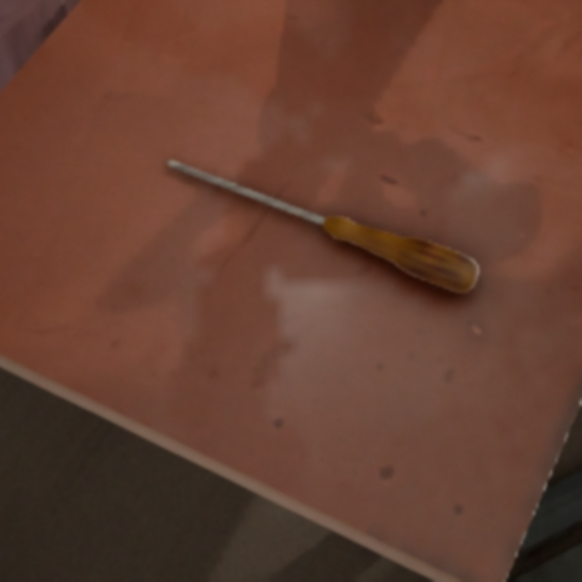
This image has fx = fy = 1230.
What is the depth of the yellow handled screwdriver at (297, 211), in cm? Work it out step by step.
Physical size ≈ 21.8 cm
Edges: (165, 162), (477, 279)
Size in the image = √((477 - 165)² + (279 - 162)²) = 333 px
Depth = focal length · physical size / size in the image = 1230 · 21.8 / 333 = 80.5 cm
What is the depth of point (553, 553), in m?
1.144
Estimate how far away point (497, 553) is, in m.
0.665
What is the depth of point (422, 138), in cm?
82.8
